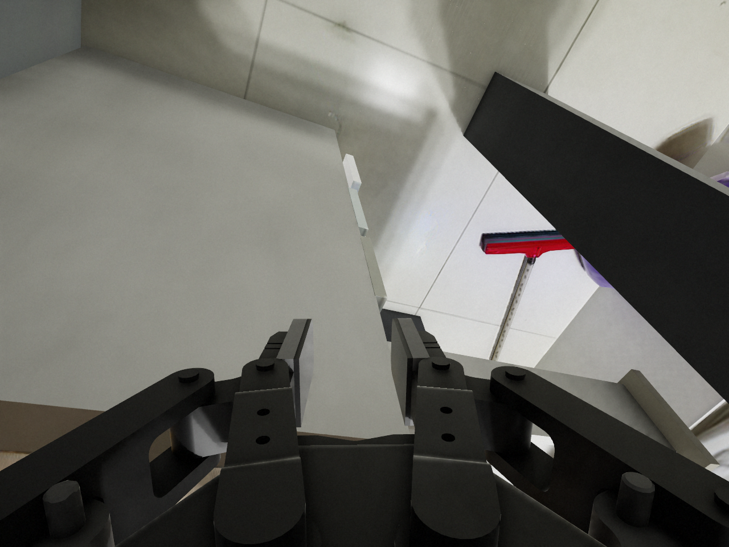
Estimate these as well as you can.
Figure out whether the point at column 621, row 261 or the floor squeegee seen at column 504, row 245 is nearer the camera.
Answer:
I'd say the point at column 621, row 261.
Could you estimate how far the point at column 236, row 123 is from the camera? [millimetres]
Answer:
That's 719 millimetres.
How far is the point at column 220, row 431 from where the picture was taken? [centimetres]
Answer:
10.6 centimetres, roughly.
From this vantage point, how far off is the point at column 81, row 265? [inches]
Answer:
Its depth is about 13.2 inches.
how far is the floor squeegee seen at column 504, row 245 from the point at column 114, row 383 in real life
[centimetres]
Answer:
Roughly 100.9 centimetres in a straight line.
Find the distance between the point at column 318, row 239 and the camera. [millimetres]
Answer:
504 millimetres, roughly.
